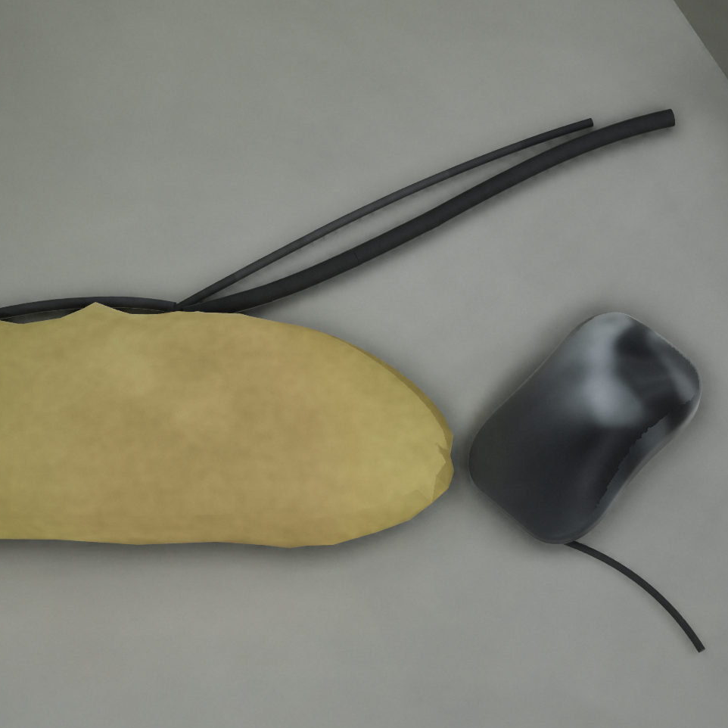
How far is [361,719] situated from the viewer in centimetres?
55.1

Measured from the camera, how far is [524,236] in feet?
2.101

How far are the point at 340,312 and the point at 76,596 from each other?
0.162 metres

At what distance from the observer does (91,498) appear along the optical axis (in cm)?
56.8

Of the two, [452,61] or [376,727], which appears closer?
[376,727]

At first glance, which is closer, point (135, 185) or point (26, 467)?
point (26, 467)

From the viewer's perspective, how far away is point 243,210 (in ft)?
2.168

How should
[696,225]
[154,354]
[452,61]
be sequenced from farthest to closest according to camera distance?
[452,61], [696,225], [154,354]

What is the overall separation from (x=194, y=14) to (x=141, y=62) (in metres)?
0.036

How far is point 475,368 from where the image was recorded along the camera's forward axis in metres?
0.614

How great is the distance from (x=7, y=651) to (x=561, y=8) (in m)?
0.383

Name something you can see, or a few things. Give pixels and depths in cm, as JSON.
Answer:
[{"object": "mouse", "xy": [617, 362], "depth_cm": 56.9}, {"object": "desk cables", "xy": [266, 292], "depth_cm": 63.1}]

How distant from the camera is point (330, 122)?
0.678m

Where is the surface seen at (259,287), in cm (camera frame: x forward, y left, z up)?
(63.3, 4.5, 3.3)

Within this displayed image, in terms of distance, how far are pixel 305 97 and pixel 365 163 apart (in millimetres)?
48

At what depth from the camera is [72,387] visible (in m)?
0.581

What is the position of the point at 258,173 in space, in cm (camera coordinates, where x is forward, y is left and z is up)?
(66.9, 4.8, 8.6)

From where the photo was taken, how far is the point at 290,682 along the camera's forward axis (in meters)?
0.560
